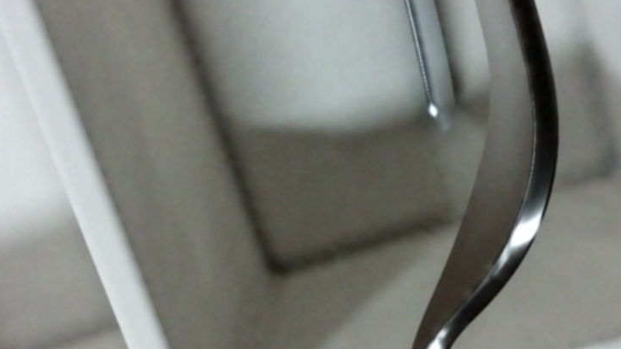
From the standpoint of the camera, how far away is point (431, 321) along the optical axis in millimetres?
91

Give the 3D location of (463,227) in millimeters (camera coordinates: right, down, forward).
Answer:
(17, 6, 97)

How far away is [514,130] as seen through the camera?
0.296 ft

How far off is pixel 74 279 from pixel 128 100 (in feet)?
0.185

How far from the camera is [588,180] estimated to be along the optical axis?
0.174 m

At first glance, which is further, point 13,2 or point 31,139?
point 31,139

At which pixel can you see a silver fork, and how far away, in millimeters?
(421,10), 155 millimeters

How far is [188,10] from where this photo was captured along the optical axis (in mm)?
171

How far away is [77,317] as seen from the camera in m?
0.186

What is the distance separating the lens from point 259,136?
0.176 m

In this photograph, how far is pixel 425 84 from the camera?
0.511ft

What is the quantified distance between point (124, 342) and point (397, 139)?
0.069m

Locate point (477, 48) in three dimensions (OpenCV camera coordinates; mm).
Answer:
(33, -25, 171)

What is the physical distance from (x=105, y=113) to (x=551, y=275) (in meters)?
0.080

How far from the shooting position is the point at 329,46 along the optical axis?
0.172 m

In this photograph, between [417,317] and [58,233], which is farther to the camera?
[58,233]

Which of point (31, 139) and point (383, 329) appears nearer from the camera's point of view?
point (383, 329)
